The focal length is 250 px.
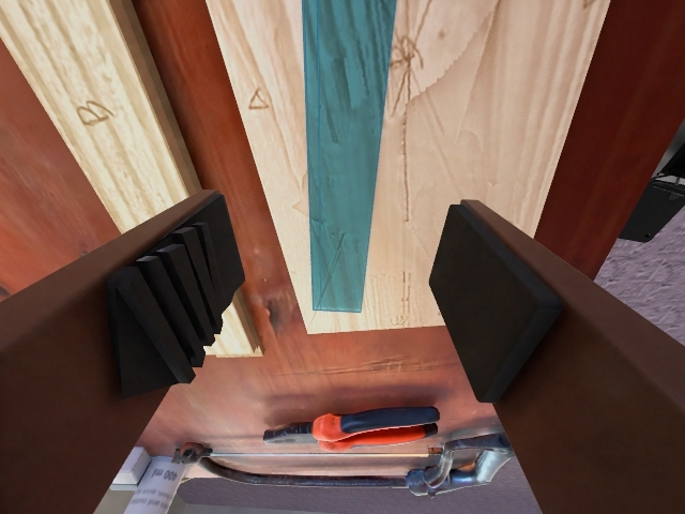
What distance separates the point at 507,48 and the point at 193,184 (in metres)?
0.15

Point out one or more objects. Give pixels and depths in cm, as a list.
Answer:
- hacksaw (438,473): 33.9 cm
- long slat (186,160): 12.8 cm
- teal plastic ruler (334,58): 9.6 cm

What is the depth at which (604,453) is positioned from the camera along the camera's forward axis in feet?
0.09

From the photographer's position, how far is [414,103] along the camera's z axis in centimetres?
10.5

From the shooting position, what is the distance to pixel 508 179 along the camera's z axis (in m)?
0.12

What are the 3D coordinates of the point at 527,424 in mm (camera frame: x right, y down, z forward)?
(28, 25, 38)

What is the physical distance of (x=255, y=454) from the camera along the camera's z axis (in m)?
0.34

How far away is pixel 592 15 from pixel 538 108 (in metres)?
0.03

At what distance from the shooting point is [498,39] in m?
0.09

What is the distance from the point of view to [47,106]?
0.352ft

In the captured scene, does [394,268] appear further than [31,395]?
Yes

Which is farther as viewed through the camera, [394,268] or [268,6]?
[394,268]

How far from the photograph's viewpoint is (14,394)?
25 millimetres

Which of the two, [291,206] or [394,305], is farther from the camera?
[394,305]

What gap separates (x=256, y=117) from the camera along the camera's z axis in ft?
0.36

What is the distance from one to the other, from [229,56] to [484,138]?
0.11m

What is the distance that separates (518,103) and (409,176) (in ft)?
0.17

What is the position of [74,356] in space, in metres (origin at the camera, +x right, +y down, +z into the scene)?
(-0.032, 0.012, 0.030)
